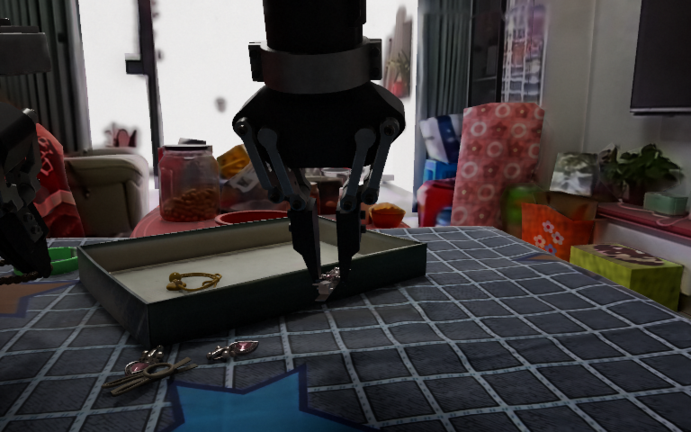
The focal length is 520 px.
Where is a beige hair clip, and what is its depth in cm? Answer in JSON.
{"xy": [161, 374], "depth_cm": 31.5}
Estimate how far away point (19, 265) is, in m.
0.34
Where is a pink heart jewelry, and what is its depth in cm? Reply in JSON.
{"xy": [242, 346], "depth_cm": 35.9}
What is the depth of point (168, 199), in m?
1.38
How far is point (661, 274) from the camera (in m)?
1.87
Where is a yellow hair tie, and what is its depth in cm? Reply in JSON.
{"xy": [176, 283], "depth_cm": 47.4}
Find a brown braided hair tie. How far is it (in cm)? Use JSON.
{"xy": [31, 277], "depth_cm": 34.3}
